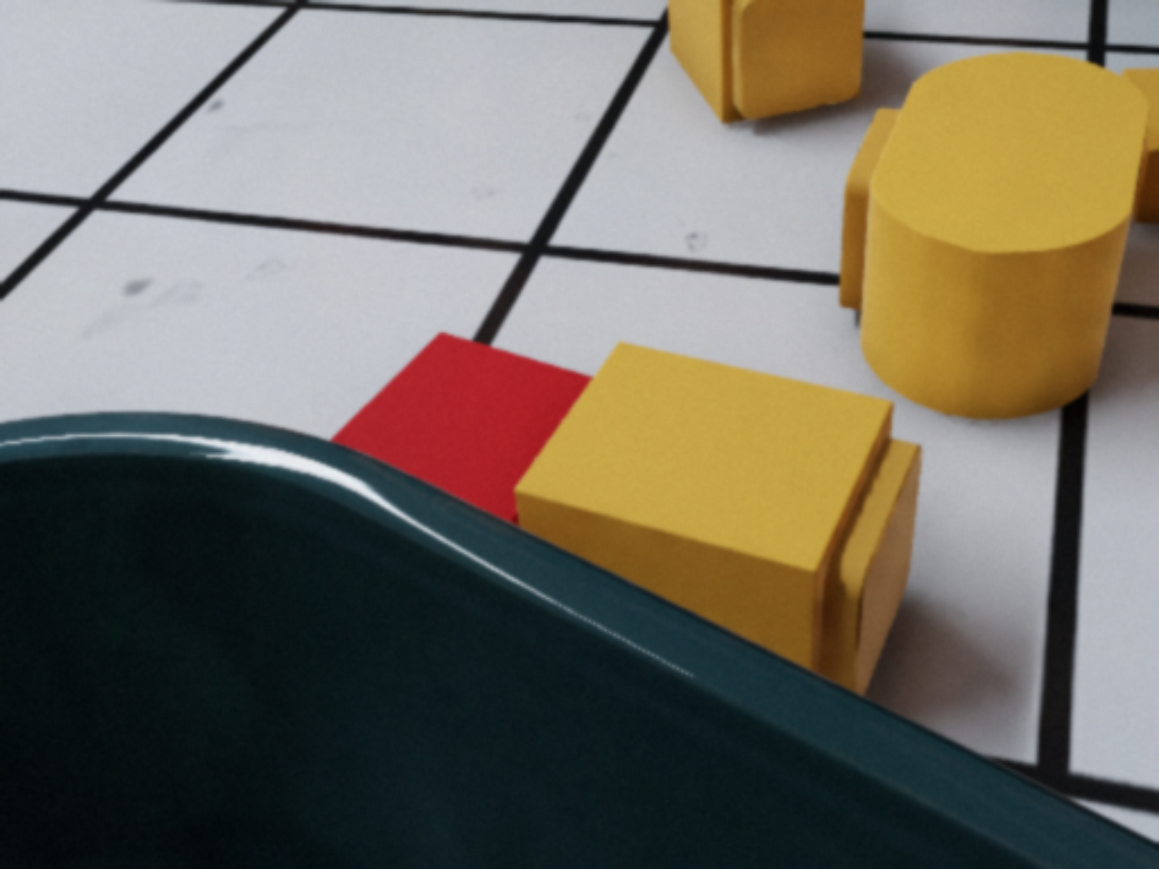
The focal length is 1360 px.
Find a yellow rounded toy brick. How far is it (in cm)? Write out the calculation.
Pixel: (1006, 202)
Opposite edges: (844, 203), (1122, 258)
Apparent span = √((1122 − 844)² + (258 − 203)²) = 283 px
Physical span ≈ 4.3 cm
Distance from the camera = focal length × physical span / apparent span = 1360 × 4.3 / 283 = 20.7 cm
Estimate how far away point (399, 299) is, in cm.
25.4
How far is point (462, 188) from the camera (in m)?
0.282
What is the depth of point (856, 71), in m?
0.287
